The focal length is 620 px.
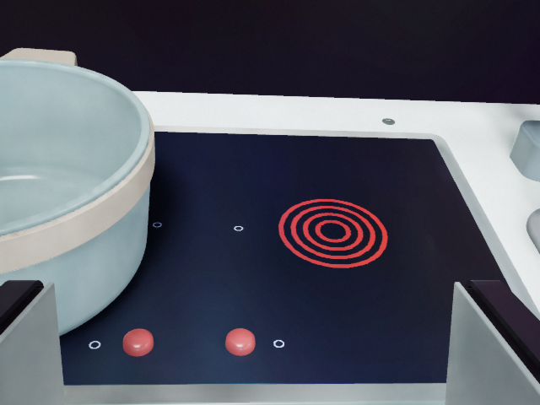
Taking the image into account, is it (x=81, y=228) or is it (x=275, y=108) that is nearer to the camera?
(x=81, y=228)

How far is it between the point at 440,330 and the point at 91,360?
0.422 ft

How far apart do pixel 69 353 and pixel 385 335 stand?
0.374ft

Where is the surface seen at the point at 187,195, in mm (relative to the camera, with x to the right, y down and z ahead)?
(-39, -3, 296)

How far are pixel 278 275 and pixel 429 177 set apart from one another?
0.368 feet

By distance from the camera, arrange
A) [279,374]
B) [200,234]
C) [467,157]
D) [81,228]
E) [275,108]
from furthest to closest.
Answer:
[275,108] → [467,157] → [200,234] → [279,374] → [81,228]

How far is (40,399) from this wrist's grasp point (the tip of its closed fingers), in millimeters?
39

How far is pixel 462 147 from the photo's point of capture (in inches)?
14.03

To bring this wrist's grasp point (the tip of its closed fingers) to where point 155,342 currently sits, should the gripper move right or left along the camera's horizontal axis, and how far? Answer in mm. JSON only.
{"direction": "left", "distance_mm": 38}

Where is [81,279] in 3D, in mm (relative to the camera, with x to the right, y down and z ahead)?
(-62, 25, 206)

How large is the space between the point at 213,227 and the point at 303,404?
0.319 feet

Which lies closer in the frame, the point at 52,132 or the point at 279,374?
the point at 279,374

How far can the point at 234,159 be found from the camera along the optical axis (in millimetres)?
325

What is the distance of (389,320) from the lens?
0.785 feet

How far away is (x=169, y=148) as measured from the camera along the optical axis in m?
0.33

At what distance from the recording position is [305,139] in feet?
1.13

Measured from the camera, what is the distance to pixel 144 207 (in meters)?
0.23

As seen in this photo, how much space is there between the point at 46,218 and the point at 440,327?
148 mm

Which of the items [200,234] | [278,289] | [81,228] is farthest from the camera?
[200,234]

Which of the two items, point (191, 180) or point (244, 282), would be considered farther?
point (191, 180)

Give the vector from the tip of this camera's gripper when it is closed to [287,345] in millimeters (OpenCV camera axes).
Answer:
(9, 26, 108)

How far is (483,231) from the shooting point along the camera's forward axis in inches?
11.36

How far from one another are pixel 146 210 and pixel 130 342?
49mm

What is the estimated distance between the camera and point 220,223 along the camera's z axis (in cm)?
28.1

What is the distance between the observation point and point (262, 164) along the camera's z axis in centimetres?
32.2

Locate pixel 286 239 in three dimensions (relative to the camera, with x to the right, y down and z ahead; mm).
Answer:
(7, 16, 275)

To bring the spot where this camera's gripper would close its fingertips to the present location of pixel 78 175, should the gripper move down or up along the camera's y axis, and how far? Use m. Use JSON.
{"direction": "up", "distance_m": 0.039}
